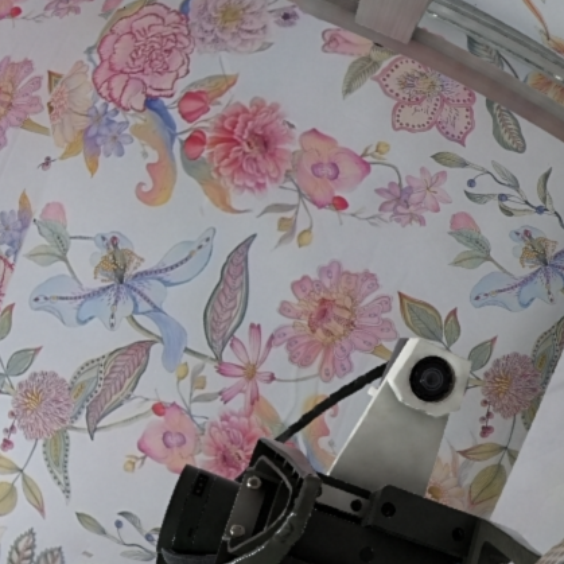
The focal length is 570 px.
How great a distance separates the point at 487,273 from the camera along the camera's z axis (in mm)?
730

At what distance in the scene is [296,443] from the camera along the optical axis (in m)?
0.72

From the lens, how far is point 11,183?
75.9 cm

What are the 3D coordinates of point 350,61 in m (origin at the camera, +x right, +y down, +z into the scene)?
(0.078, -0.307, 0.754)

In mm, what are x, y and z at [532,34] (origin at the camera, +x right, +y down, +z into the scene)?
(319, -369, 711)

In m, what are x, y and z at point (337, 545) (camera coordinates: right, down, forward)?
(0.022, 0.115, 0.232)

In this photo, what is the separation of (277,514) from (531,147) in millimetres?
689

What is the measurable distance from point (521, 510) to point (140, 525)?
19.87 inches

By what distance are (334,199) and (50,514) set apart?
57.8 centimetres

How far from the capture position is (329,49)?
75.6cm

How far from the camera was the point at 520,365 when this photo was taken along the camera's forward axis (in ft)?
2.36

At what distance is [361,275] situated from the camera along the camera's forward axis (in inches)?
28.92

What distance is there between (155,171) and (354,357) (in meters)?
0.36

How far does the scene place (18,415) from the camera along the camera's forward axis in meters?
0.74

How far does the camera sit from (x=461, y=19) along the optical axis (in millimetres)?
727

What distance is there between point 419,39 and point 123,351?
578mm

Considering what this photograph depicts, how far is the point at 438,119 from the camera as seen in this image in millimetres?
745
